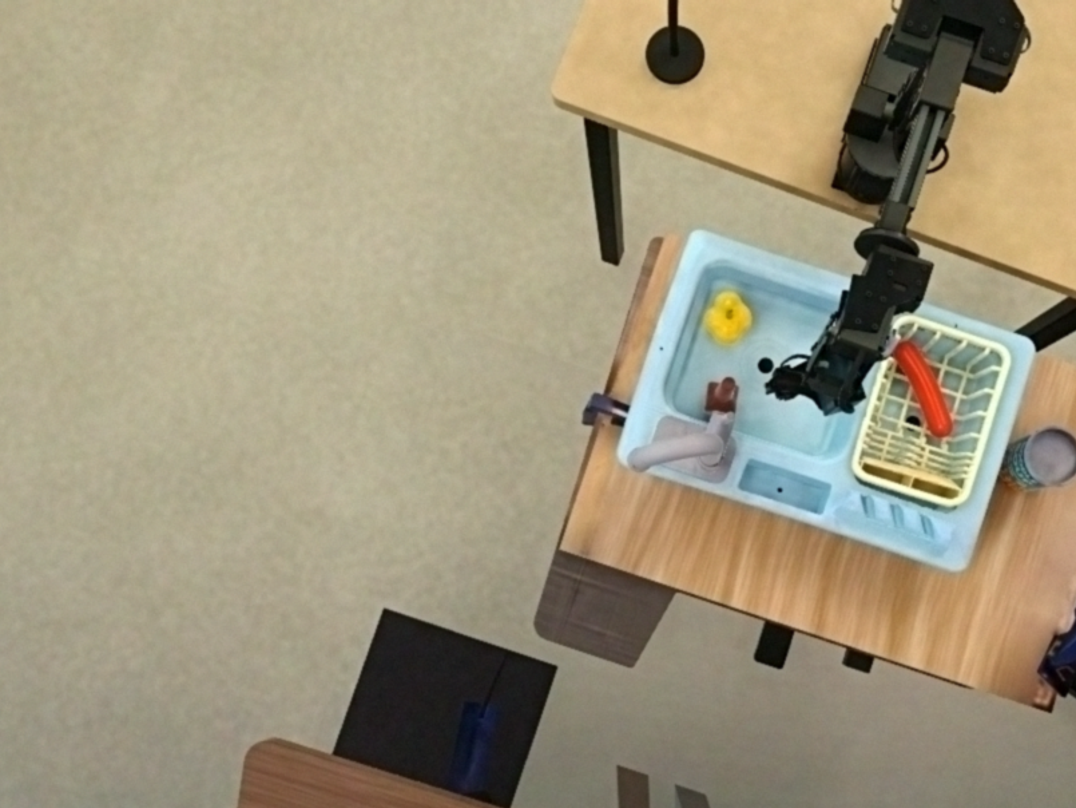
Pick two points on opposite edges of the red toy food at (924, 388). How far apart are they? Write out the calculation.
Actual size ≈ 11.5 cm
Opposite edges: (901, 341), (947, 435)
Size in pixels = √((947 - 901)² + (435 - 341)²) = 105 px
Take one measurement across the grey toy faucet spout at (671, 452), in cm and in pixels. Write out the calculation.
Actual size ≈ 8.6 cm
Opposite edges: (628, 454), (723, 450)
Size in pixels = √((723 - 628)² + (454 - 450)²) = 95 px
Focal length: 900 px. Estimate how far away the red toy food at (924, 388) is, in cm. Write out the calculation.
Depth = focal length · actual size / size in pixels = 900 · 11.5 / 105 = 98.6 cm
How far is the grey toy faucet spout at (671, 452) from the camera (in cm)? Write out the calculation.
Depth = focal length · actual size / size in pixels = 900 · 8.6 / 95 = 81.5 cm
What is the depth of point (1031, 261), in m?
1.09
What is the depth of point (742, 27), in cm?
110.7
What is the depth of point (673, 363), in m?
0.97
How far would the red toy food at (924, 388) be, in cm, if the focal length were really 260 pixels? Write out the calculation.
Depth = focal length · actual size / size in pixels = 260 · 11.5 / 105 = 28.5 cm
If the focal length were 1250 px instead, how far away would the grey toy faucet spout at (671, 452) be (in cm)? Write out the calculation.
Depth = focal length · actual size / size in pixels = 1250 · 8.6 / 95 = 113.2 cm
